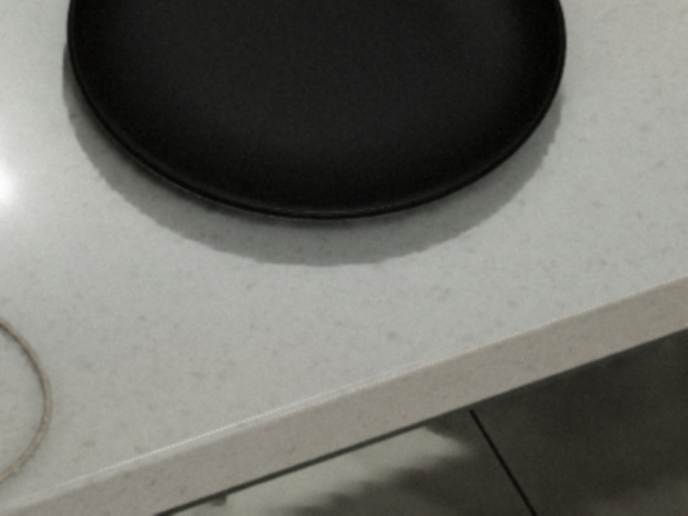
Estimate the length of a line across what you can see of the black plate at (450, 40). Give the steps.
Real size ≈ 20.3 cm
Opposite edges: (66, 36), (566, 36)
Apparent size = 566 - 66 = 500 px
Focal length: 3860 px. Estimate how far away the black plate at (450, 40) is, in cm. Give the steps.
Distance from the camera = focal length × real size / apparent size = 3860 × 20.3 / 500 = 156.7 cm
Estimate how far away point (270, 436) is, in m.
1.463
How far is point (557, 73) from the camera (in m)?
1.546
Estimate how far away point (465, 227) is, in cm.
151.9
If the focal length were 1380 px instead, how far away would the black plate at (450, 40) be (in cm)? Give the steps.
Distance from the camera = focal length × real size / apparent size = 1380 × 20.3 / 500 = 56.0 cm
